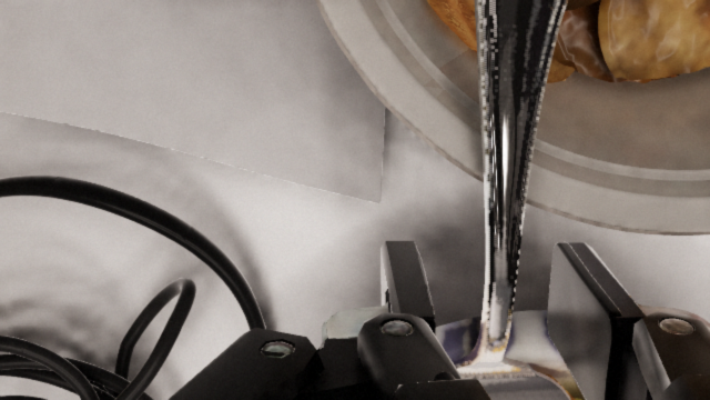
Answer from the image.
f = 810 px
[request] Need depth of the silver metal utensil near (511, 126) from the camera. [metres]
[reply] 0.144
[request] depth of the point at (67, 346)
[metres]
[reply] 0.231
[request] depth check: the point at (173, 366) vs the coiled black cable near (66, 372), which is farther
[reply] point at (173, 366)
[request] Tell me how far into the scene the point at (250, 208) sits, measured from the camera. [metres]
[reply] 0.220
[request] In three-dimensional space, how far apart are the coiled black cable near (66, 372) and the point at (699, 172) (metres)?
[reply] 0.151
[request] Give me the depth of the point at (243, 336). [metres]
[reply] 0.123
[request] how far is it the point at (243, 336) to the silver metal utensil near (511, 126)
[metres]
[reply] 0.060
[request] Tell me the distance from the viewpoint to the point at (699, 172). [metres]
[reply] 0.156
